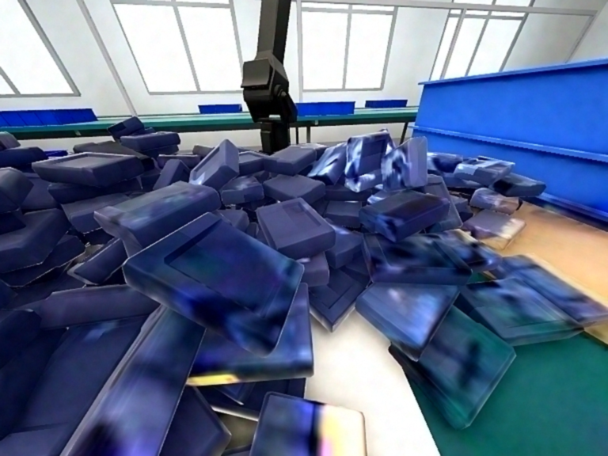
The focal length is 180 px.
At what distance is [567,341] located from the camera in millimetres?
99

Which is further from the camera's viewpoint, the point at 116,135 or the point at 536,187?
the point at 116,135

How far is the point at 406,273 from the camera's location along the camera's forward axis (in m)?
0.091

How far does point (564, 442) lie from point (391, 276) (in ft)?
0.278

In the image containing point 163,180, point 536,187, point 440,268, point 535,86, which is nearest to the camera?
point 440,268

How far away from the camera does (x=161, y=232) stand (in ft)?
0.283

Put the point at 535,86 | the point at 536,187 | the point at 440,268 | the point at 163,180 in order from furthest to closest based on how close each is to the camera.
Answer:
the point at 535,86, the point at 536,187, the point at 163,180, the point at 440,268

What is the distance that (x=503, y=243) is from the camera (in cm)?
15.1

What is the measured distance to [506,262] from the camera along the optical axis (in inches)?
4.96

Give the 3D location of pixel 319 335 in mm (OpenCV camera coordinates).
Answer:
(9, 61, 102)

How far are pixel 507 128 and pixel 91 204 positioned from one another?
1.443ft

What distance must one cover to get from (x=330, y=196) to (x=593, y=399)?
178 mm

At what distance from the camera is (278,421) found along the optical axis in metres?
0.056

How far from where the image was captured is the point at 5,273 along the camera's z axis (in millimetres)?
95

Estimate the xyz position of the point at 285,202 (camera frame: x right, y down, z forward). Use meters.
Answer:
(-0.013, -0.018, 0.123)

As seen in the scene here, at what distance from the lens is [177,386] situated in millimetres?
46

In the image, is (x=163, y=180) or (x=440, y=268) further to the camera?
(x=163, y=180)

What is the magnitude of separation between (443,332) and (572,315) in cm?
7.3

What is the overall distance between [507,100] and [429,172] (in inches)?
5.38

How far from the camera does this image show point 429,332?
79mm

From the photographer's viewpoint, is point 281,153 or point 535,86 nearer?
point 281,153

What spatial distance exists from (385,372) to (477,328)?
0.173 ft

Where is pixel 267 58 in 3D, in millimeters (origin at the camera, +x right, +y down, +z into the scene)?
(-61, -281, 299)
